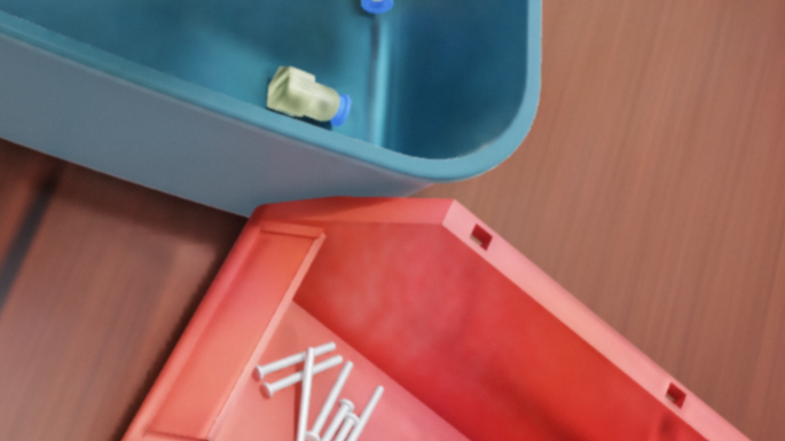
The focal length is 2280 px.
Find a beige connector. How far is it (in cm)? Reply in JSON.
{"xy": [316, 104], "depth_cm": 71.2}
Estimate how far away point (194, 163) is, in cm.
65.8
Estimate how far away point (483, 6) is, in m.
0.717
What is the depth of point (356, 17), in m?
0.750
